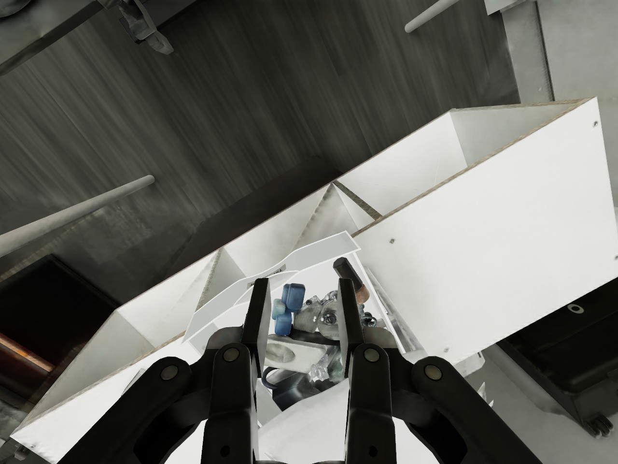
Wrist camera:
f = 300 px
**Question:** How much more distant than the blue rounded block at (285,307) is pixel (300,136)? Answer in centimeters. Tell me briefly.
**Answer:** Estimated 88.1 centimeters.

**Question:** Compute the depth of pixel (375,333) in camera coordinates. Answer in centimeters. Answer in a sentence.
**Answer:** Its depth is about 11.3 centimeters.

**Question:** How much further away from here is pixel (293,319) than pixel (501,445)? Answer in centimeters. Tell me briefly.
**Answer:** Looks like 20.2 centimeters.

